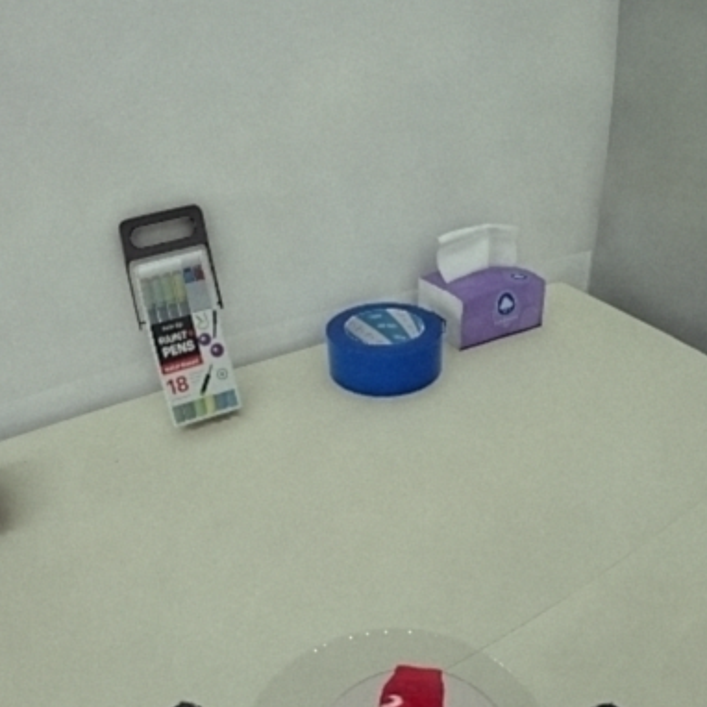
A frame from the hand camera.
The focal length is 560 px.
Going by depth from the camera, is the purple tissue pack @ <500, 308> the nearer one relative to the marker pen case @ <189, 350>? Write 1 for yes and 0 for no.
0
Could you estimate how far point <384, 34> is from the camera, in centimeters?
51.8
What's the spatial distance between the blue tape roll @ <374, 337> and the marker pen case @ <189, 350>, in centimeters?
21.0
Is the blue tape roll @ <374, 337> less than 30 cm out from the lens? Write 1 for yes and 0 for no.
0
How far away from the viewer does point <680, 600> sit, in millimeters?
300
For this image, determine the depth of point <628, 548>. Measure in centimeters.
34.6
